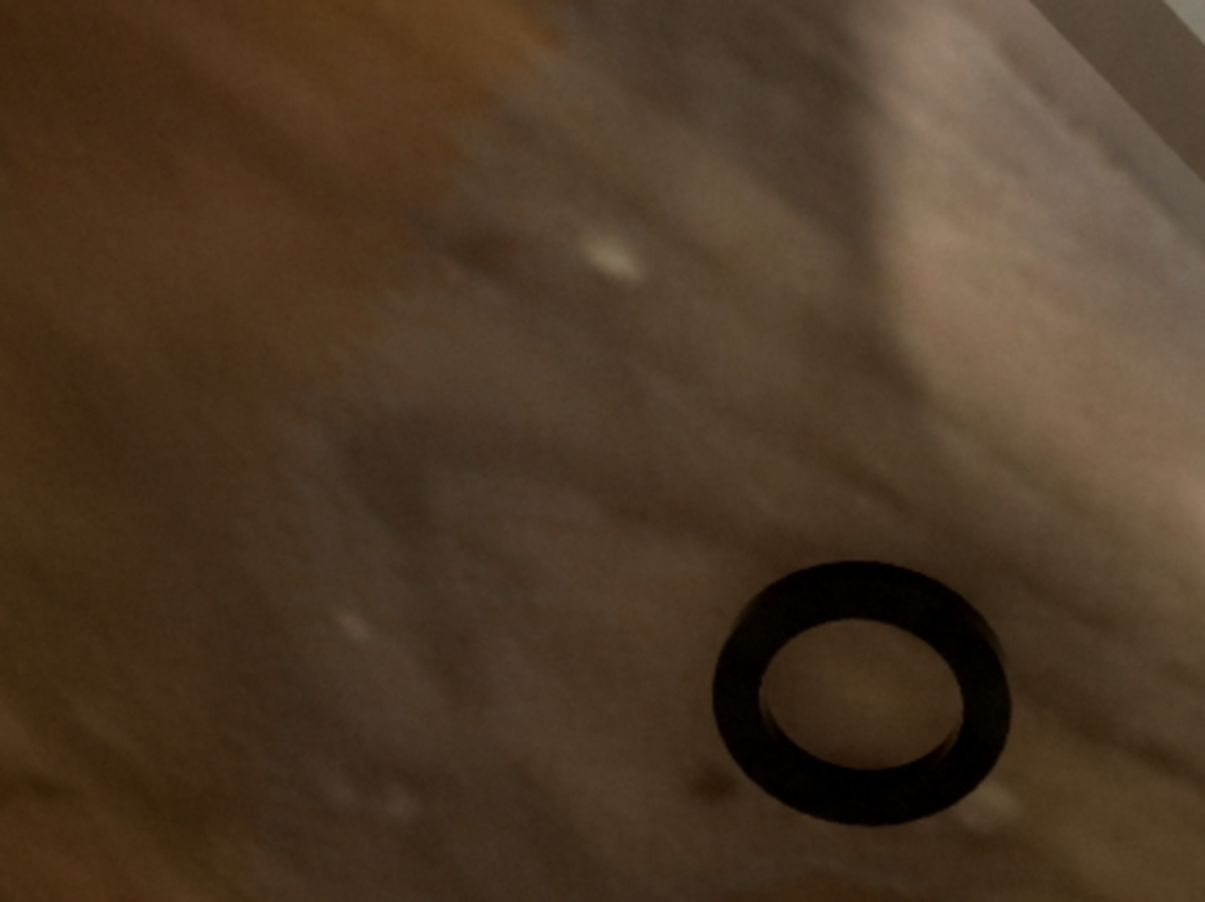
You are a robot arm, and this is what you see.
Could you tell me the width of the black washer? 2.0 cm
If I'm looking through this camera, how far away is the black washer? 13.3 cm
